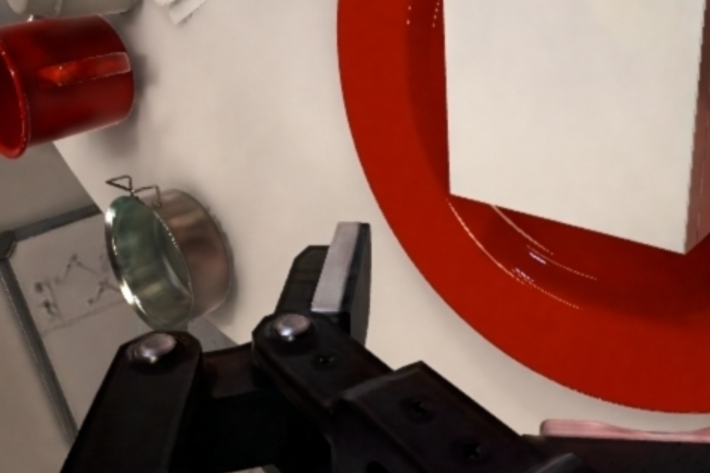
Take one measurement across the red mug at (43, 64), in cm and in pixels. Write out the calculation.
True span: about 7.7 cm
Endpoints: (28, 21), (68, 136)
Apparent span = sqrt((68 - 28)^2 + (136 - 21)^2) = 122 px
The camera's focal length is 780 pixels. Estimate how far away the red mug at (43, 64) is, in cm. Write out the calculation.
Distance from the camera = focal length * true span / apparent span = 780 * 7.7 / 122 = 49.2 cm
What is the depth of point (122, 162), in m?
0.586
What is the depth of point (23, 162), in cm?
128.9
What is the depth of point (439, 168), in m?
0.359
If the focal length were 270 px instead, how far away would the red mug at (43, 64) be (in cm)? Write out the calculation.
Distance from the camera = focal length * true span / apparent span = 270 * 7.7 / 122 = 17.0 cm
